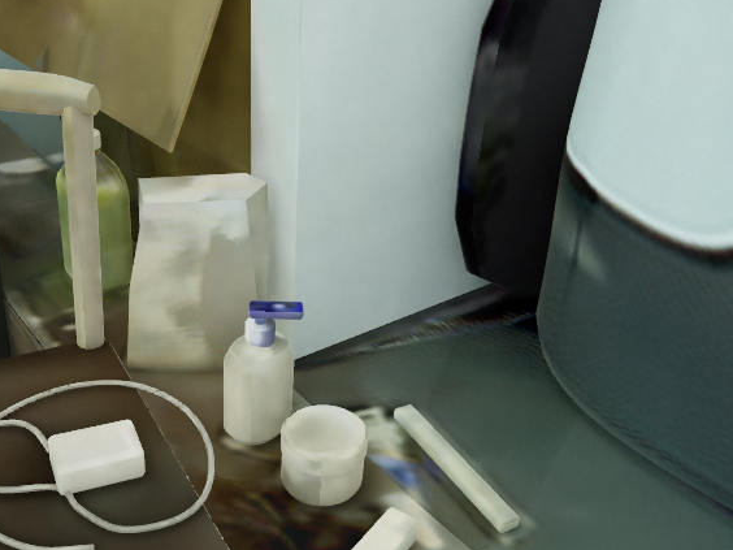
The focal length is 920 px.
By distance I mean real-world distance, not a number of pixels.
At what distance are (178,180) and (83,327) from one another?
8.26 inches

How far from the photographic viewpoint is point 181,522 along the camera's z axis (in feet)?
2.29

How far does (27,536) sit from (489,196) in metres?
0.65

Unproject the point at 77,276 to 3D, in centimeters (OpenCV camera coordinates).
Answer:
(-26.5, 0.1, 84.1)

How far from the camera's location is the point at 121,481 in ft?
2.39

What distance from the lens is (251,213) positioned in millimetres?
971

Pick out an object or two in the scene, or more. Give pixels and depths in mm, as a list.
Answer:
- long thin box [477, 497]: 888 mm
- cream round jar [326, 492]: 866 mm
- white charger [86, 449]: 722 mm
- small white box [385, 537]: 813 mm
- cream bag [204, 306]: 1010 mm
- white bottle blue nozzle [247, 406]: 914 mm

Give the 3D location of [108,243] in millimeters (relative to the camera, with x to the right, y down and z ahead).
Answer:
(-322, -39, 1143)

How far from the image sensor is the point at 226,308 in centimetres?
101.3

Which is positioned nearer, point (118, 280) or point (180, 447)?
point (180, 447)

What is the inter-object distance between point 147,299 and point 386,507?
1.137ft

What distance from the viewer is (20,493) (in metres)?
0.71

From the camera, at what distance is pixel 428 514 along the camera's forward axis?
88.1 cm

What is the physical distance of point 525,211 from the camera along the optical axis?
1.15m

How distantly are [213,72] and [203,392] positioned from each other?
1.224 ft

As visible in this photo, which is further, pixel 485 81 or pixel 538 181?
pixel 538 181

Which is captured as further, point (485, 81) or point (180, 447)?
point (485, 81)

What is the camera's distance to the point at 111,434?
739 mm
